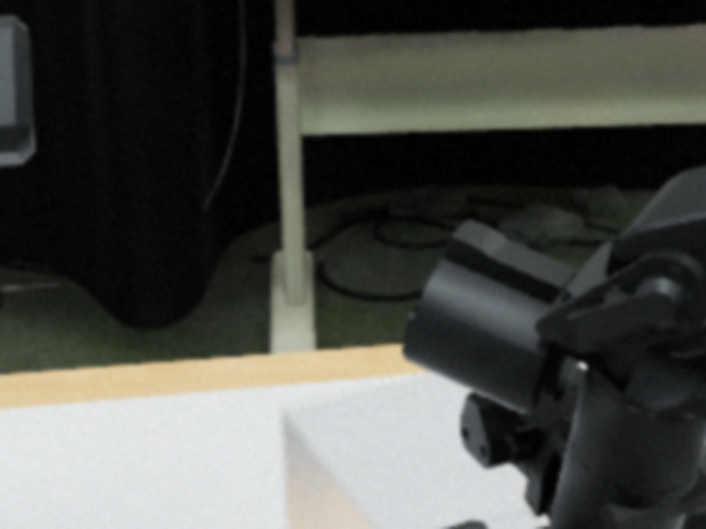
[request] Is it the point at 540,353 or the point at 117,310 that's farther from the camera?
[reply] the point at 117,310
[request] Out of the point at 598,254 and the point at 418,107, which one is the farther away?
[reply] the point at 418,107
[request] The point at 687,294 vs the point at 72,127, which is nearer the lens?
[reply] the point at 687,294
